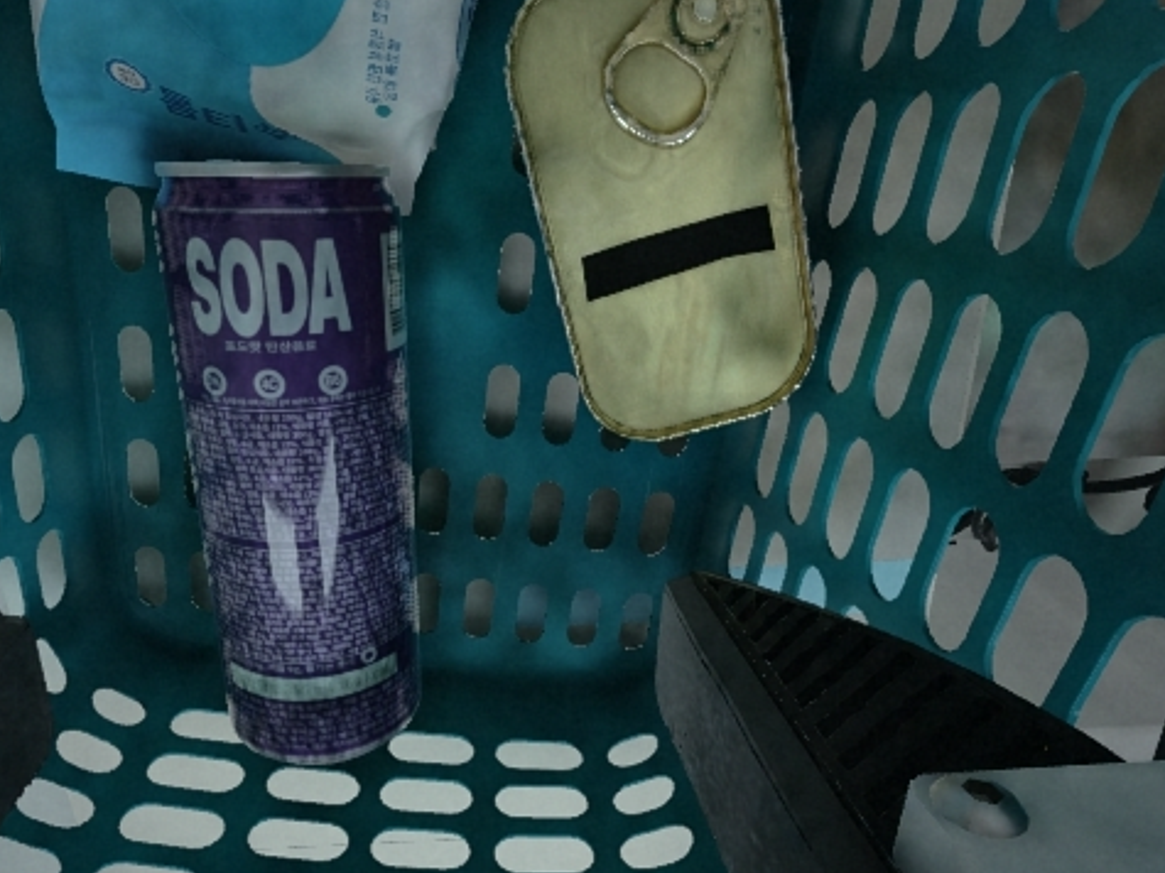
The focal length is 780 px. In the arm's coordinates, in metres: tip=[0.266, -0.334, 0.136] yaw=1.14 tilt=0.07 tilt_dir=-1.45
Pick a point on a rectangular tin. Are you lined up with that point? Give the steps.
Rectangular tin: at (660, 256)
Where the gripper would land: (422, 428)
Error right in the image ~ 0.056 m
Error up in the image ~ 0.057 m
Image right, in the arm's axes = (cos(yaw), sin(yaw)) = (cos(1.14), sin(1.14)) = (0.418, 0.909)
Image up, in the arm's axes = (-sin(yaw), cos(yaw)) = (-0.909, 0.418)
Move = error right * image right + error up * image up = 0.056 * (0.418, 0.909) + 0.057 * (-0.909, 0.418) = (-0.028, 0.075) m
Goal = tip + move = (0.266, -0.334) + (-0.028, 0.075) = (0.238, -0.259) m
Length of the move = sqrt((-0.028)**2 + 0.075**2) = 0.080 m
Lined up (within 0.02 m)? 0.080 >= 0.02, so no
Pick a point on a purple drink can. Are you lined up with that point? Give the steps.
Purple drink can: at (302, 486)
Where the gripper would land: (422, 428)
Error right in the image ~ -0.025 m
Error up in the image ~ 0.003 m
Image right, in the arm's axes = (cos(yaw), sin(yaw)) = (cos(1.14), sin(1.14)) = (0.418, 0.909)
Image up, in the arm's axes = (-sin(yaw), cos(yaw)) = (-0.909, 0.418)
Move = error right * image right + error up * image up = -0.025 * (0.418, 0.909) + 0.003 * (-0.909, 0.418) = (-0.013, -0.021) m
Goal = tip + move = (0.266, -0.334) + (-0.013, -0.021) = (0.253, -0.355) m
Length of the move = sqrt((-0.013)**2 + (-0.021)**2) = 0.025 m
Lined up (within 0.02 m)? 0.025 >= 0.02, so no
